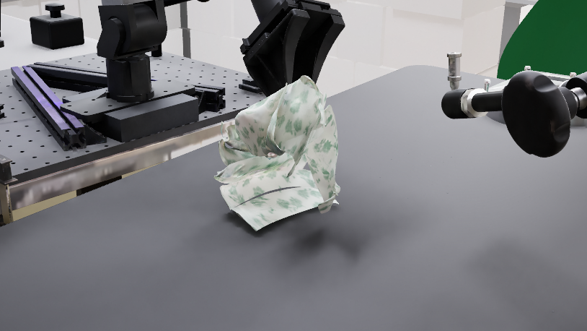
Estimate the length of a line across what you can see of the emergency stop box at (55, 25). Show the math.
True size ≈ 10.8 cm
Opposite edges: (30, 28), (82, 22)
Apparent size = √((82 − 30)² + (28 − 22)²) = 52 px
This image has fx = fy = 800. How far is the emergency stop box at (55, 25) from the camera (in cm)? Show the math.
Distance from the camera = focal length × true size ÷ apparent size = 800 × 10.8 ÷ 52 = 166.2 cm
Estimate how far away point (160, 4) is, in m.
1.120
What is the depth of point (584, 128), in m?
1.270
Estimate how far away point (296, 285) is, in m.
0.796
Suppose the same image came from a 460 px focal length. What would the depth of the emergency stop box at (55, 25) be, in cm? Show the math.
Distance from the camera = focal length × true size ÷ apparent size = 460 × 10.8 ÷ 52 = 95.5 cm
